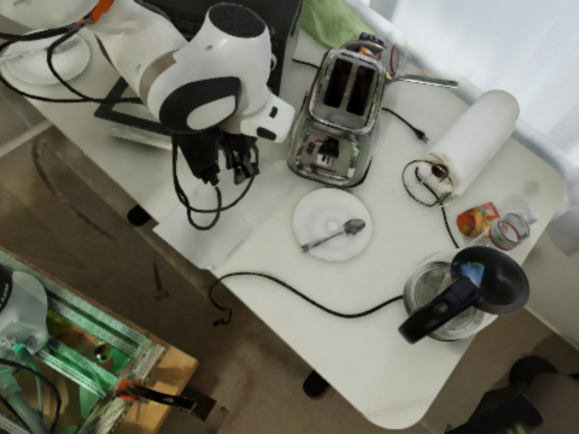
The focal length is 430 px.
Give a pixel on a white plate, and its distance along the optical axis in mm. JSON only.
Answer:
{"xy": [321, 213], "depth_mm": 939}

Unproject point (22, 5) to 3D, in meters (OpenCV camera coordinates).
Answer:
(-0.195, -0.155, 0.334)

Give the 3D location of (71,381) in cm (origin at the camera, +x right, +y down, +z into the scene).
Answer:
(-36.1, 27.5, 75.3)

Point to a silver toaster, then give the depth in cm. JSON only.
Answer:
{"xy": [335, 144], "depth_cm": 85.1}

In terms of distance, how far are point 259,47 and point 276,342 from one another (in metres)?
1.195

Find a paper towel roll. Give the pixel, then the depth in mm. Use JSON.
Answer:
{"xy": [455, 157], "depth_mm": 914}

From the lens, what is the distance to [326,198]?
949mm

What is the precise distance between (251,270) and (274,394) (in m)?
0.773

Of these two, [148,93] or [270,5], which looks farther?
[270,5]

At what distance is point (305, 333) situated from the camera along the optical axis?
825 millimetres

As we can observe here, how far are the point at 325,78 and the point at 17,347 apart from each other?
2.310 feet

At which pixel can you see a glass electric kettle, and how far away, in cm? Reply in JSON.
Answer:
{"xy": [484, 289], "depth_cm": 66.7}

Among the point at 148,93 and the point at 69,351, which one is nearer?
the point at 148,93

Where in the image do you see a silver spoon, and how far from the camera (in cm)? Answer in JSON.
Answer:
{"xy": [358, 227], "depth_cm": 92.7}

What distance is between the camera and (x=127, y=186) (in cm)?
92.4

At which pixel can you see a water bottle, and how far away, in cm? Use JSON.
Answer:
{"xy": [503, 238], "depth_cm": 81.2}

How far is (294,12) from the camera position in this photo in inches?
36.42

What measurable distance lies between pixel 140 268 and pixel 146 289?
0.086m

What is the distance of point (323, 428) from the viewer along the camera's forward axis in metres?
1.432

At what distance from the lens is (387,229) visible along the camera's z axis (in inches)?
37.10

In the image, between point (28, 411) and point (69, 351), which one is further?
point (69, 351)

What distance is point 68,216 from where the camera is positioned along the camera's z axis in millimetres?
1673

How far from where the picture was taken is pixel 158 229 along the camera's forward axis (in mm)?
884
